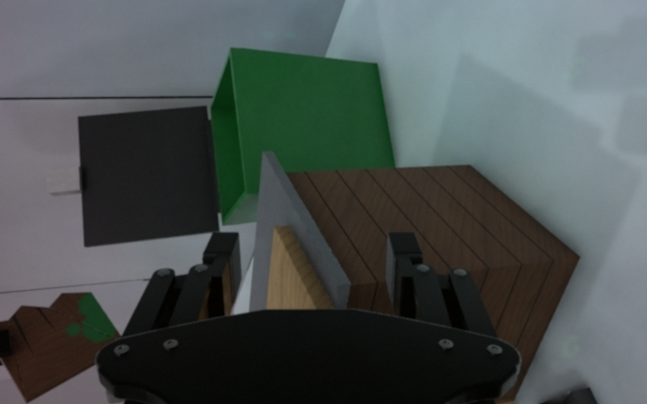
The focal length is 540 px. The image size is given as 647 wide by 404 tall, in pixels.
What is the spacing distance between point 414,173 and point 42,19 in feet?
1.010

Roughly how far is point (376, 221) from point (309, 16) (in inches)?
11.27

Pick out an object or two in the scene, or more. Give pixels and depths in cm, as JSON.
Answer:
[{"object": "broken panel", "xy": [35, 340], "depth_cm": 42.0}, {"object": "bin", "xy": [299, 103], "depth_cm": 38.0}]

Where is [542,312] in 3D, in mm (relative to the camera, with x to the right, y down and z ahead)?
(102, 52, 254)

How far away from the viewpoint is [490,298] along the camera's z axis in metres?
0.235

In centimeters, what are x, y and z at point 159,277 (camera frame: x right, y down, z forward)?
(-4.6, 2.1, 15.3)

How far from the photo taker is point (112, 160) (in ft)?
1.462

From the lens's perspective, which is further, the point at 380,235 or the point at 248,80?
the point at 248,80

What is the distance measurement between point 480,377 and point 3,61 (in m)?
0.451

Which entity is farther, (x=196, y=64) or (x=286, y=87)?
(x=196, y=64)

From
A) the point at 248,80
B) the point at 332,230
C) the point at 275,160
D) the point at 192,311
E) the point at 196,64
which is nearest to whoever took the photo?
the point at 192,311

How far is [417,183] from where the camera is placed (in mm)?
282

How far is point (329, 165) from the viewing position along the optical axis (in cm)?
37.6

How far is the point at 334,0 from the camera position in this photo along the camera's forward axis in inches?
18.27

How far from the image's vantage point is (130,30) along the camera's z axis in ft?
1.426

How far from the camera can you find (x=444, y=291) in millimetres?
154

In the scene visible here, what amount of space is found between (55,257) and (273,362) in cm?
68.7

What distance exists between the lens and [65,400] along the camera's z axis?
1.283 meters
